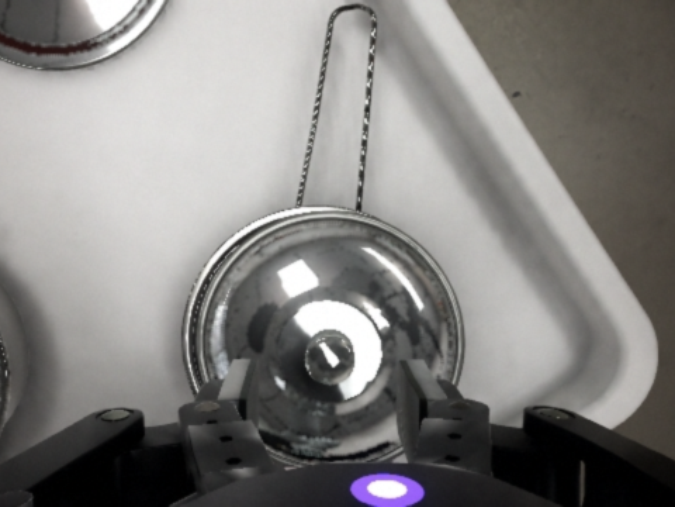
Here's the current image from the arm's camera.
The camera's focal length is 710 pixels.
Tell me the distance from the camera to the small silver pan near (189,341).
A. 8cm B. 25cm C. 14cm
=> B.
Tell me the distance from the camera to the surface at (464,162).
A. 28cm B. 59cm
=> A.
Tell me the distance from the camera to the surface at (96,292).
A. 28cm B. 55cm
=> A.
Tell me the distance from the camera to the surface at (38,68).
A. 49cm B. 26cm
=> B.
